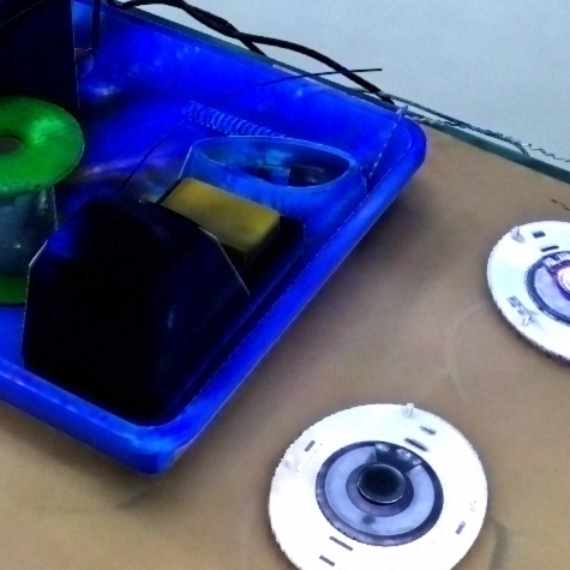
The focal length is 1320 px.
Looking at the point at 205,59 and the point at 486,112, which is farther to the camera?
the point at 486,112

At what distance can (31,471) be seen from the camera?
1.588 feet

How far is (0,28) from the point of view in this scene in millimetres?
562

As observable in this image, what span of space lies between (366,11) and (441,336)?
4.927 feet

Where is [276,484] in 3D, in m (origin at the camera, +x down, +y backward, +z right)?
(0.072, -0.482, -0.003)

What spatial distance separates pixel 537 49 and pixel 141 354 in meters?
1.576

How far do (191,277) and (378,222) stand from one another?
145 mm

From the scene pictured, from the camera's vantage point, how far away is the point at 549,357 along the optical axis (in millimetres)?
542

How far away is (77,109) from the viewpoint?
0.625m

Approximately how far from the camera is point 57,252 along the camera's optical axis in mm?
466

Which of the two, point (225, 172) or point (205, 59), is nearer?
point (225, 172)

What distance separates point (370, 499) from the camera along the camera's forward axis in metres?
0.474

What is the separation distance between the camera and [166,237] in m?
0.475

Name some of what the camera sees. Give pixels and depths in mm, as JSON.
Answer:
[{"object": "blue ring", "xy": [330, 192], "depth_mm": 571}, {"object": "white speaker disc", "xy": [383, 528], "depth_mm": 469}, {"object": "green spool", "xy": [9, 168], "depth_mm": 506}]

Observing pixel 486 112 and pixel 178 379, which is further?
pixel 486 112

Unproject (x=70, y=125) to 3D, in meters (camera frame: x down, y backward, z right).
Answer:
(-0.064, -0.527, -0.086)

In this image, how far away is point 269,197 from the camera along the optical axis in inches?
22.42

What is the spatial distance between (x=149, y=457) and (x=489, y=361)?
0.150 m
